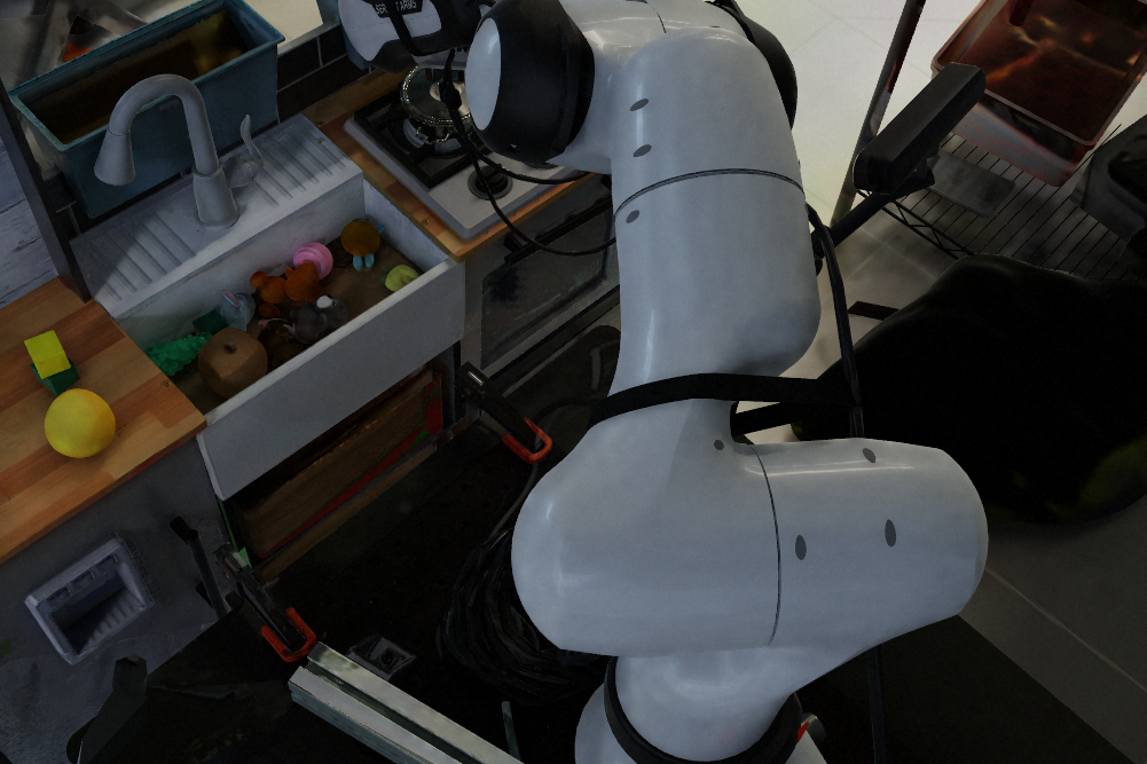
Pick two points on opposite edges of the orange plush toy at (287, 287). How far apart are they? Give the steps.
Actual size ≈ 7.0 cm
Endpoints: (260, 297), (319, 277)
Size in the image = √((319 − 260)² + (297 − 277)²) = 62 px
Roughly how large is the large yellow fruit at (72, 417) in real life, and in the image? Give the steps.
Actual size ≈ 6.5 cm
Endpoints: (54, 399), (104, 449)
Size in the image = √((104 − 54)² + (449 − 399)²) = 71 px
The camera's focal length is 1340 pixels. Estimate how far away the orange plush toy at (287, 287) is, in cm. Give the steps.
Distance = focal length × actual size ÷ size in the image = 1340 × 7.0 ÷ 62 = 151.3 cm
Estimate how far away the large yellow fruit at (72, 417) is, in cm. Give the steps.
Distance = focal length × actual size ÷ size in the image = 1340 × 6.5 ÷ 71 = 122.7 cm
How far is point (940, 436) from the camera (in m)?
1.971
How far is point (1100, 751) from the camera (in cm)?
110.2
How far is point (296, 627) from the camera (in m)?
1.072
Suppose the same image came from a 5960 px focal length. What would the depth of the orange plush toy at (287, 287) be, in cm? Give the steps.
Distance = focal length × actual size ÷ size in the image = 5960 × 7.0 ÷ 62 = 672.9 cm
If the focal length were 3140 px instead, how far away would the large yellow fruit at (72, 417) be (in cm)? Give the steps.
Distance = focal length × actual size ÷ size in the image = 3140 × 6.5 ÷ 71 = 287.5 cm
